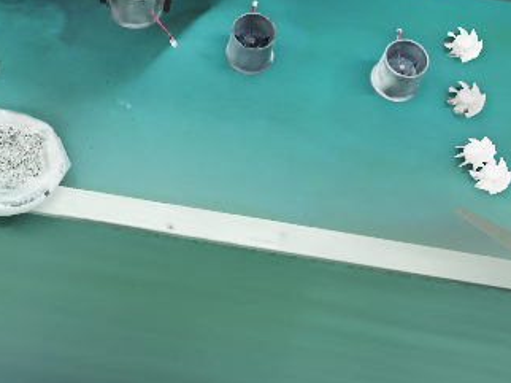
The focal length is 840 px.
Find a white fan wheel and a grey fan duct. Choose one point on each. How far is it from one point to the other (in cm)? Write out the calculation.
White fan wheel: at (462, 99), depth ≈ 99.8 cm
Grey fan duct: at (407, 54), depth ≈ 101.2 cm
Gap in the image plane ≈ 8.3 cm
Depth gap = 101.2 - 99.8 = 1.4 cm
Straight-line distance = √(gap in the image plane² + depth gap²) = √(8.3² + 1.4²) = 8.4 cm
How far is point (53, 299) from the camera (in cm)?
89.9
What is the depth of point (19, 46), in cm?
103.0
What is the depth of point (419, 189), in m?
0.962
